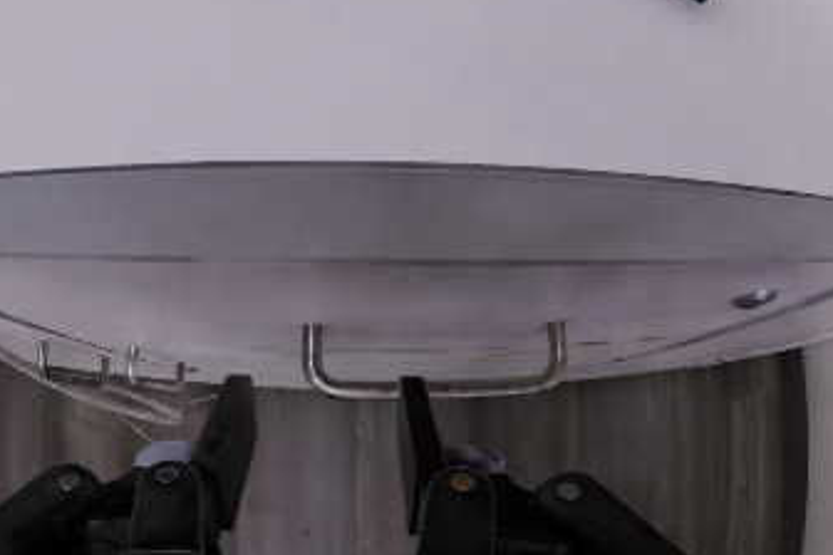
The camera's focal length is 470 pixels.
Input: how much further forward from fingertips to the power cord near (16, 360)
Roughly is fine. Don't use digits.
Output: Six inches
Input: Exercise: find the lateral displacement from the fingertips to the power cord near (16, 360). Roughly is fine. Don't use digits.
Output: Left: ten inches
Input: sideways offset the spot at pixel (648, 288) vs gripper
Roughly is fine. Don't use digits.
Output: Right: four inches
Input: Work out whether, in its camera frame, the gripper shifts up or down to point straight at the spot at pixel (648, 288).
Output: Up
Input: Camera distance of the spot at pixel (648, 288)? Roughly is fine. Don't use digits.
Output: Five inches
